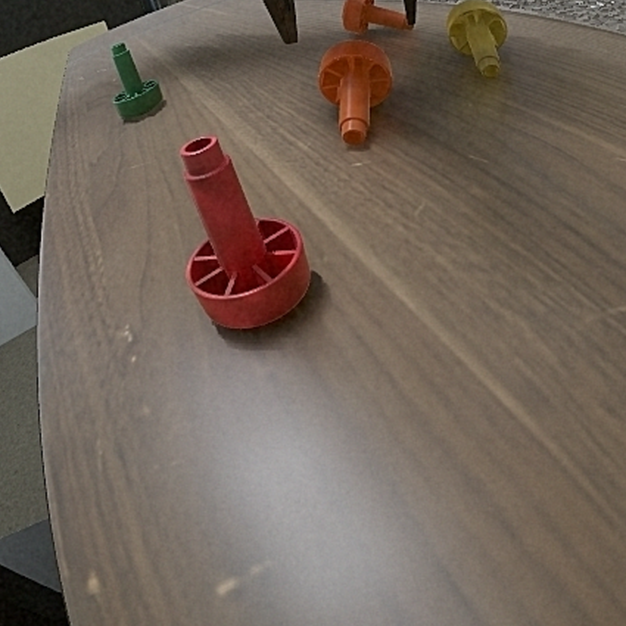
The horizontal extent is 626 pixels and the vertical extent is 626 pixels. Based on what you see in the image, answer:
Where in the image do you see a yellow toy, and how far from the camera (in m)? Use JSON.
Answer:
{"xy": [470, 28], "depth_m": 0.221}

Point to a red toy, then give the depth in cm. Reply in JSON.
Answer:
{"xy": [255, 271], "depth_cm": 12.8}

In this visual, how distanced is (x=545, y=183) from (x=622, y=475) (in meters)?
0.10

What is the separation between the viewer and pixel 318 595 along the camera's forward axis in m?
0.08

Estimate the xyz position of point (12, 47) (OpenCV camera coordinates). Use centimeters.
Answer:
(-119.3, -98.9, 145.9)

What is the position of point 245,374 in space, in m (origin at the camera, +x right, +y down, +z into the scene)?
(-0.017, 0.016, 0.124)

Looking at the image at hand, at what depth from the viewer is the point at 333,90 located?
21.7 cm

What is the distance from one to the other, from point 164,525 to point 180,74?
0.35 meters

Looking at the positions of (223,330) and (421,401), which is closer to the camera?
(421,401)

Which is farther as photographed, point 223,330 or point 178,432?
point 223,330

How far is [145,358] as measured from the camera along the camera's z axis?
13.6 centimetres

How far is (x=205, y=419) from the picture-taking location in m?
0.12

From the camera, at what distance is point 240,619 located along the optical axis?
3.22 inches

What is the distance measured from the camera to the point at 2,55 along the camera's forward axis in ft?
4.77

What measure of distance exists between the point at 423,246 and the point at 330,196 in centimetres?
4.5

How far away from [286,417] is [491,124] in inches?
5.80

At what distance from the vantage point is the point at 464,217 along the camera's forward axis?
14.6 cm

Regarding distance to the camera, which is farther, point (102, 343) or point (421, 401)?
point (102, 343)

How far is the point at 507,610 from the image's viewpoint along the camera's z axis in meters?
0.07

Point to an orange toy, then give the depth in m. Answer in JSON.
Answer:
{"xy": [367, 69], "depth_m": 0.195}

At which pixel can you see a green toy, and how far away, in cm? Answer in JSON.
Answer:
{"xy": [140, 92], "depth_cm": 28.8}
